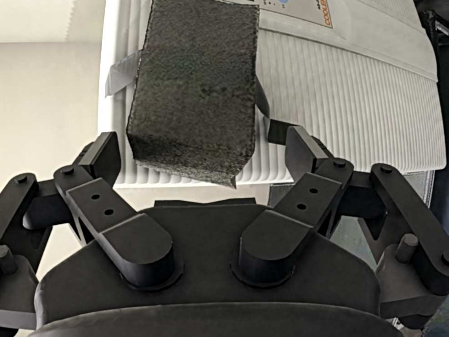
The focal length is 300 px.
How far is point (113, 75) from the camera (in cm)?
17.8
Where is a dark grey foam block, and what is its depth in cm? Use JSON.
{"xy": [192, 38], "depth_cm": 14.8}
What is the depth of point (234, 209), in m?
0.083
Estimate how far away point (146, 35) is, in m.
0.146
